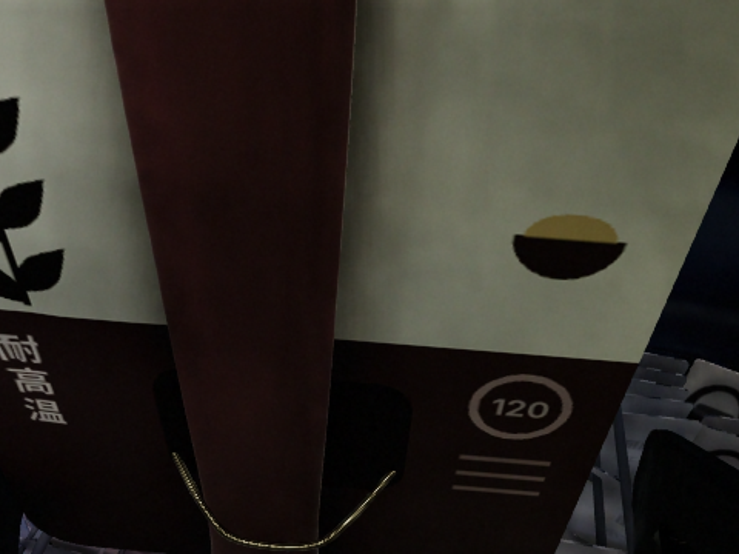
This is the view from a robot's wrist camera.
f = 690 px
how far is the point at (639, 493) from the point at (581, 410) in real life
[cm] Approximately 4.0 cm
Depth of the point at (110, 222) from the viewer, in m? Approximately 0.059 m
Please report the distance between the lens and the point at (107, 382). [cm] Approximately 7.3 cm
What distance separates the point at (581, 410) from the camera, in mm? Approximately 71 mm
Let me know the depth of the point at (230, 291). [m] Approximately 0.056 m
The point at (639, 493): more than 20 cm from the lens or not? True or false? False
